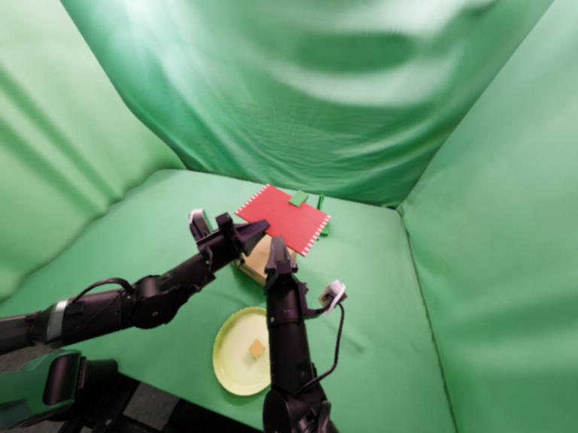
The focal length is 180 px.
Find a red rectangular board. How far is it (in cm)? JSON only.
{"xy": [287, 220], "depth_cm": 38.2}
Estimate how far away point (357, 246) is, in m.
0.677
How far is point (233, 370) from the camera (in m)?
0.447
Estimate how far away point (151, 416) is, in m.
0.896
